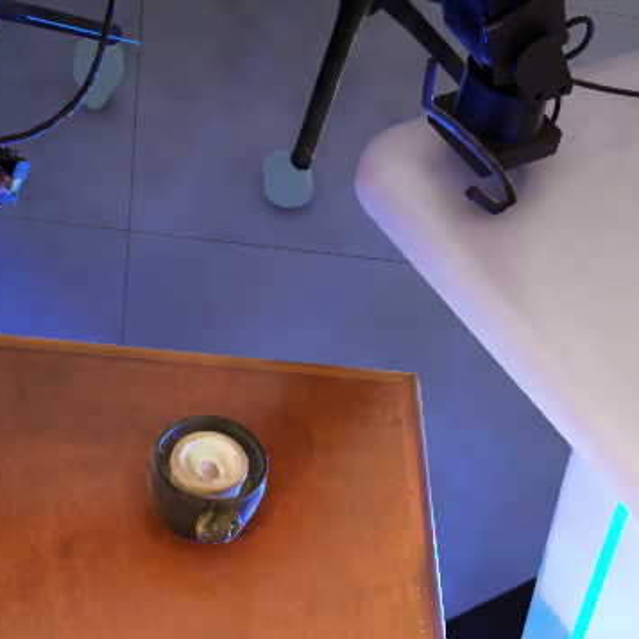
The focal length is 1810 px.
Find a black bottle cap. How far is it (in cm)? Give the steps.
Pixel: (188, 496)
Opposite edges: (185, 538), (225, 417)
Span in the image = sqrt((225 - 185)**2 + (538 - 417)**2) = 127 px
Physical span ~ 6.9 cm
Depth = focal length * physical span / span in the image = 1810 * 6.9 / 127 = 98.3 cm
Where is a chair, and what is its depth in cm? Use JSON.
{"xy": [281, 181], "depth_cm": 226.3}
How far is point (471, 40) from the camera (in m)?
1.163
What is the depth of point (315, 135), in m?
2.275
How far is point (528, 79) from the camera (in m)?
1.170
